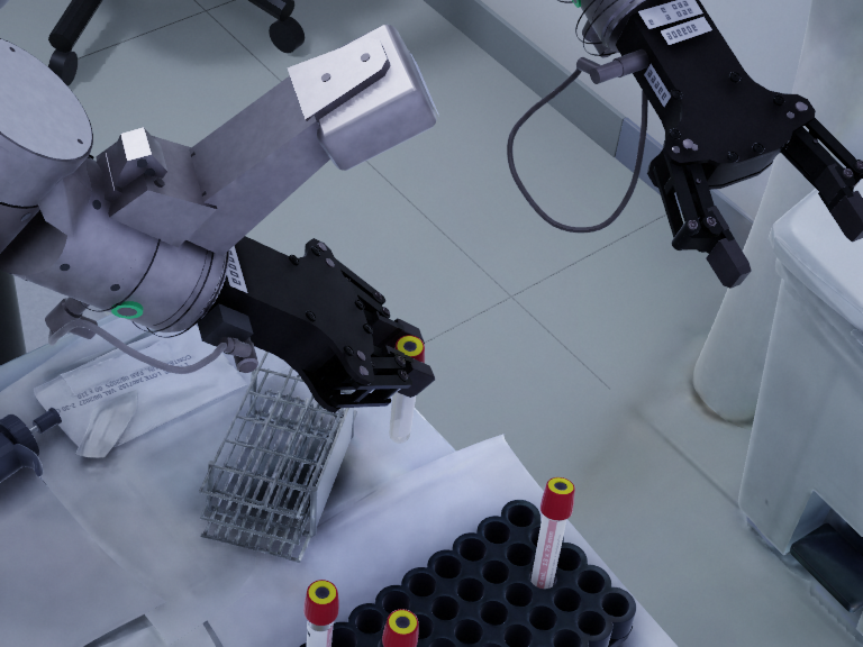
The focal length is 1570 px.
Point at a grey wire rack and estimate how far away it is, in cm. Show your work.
Pixel: (316, 493)
Edges: (223, 440), (333, 482)
Span in the image = sqrt((333 - 223)^2 + (482 - 440)^2) = 118 px
True span: about 6.6 cm
Depth = focal length * true span / span in the image = 1570 * 6.6 / 118 = 87.8 cm
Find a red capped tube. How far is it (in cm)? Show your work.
Pixel: (406, 621)
Edges: (384, 627), (417, 627)
Span in the image = 417 - 384 = 33 px
True span: about 1.6 cm
Depth = focal length * true span / span in the image = 1570 * 1.6 / 33 = 76.1 cm
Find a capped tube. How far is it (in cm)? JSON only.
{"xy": [550, 532], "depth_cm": 80.5}
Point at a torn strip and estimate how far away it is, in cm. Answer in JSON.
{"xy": [108, 417], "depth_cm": 89.7}
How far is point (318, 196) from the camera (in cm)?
220.3
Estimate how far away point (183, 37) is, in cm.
242.1
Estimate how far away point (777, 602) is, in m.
1.801
